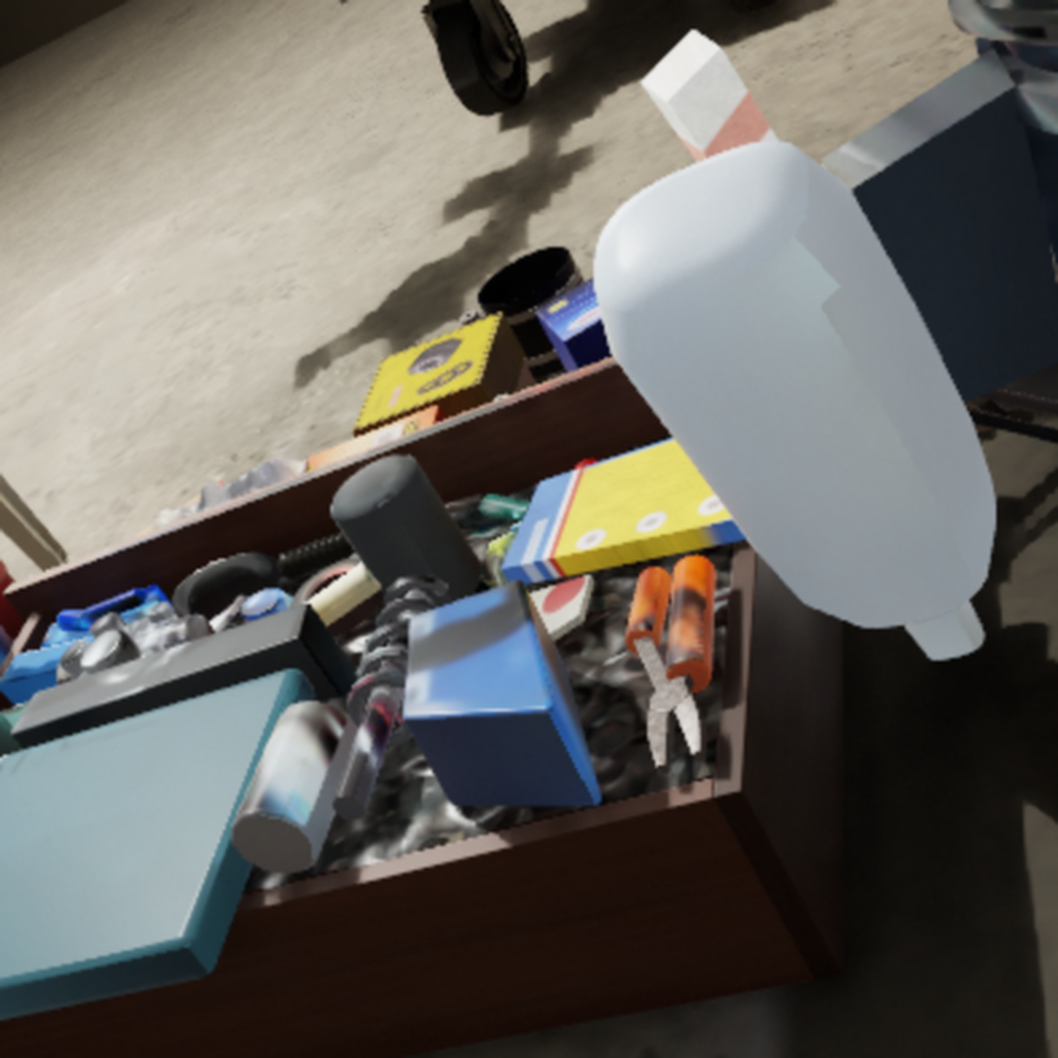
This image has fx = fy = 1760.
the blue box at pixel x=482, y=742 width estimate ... 8.7 centimetres.
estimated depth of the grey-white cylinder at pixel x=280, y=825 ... 90.3 centimetres.
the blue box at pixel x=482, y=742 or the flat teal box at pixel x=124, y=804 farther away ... The flat teal box.
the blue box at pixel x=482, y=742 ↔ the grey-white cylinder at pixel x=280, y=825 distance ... 12.1 centimetres.
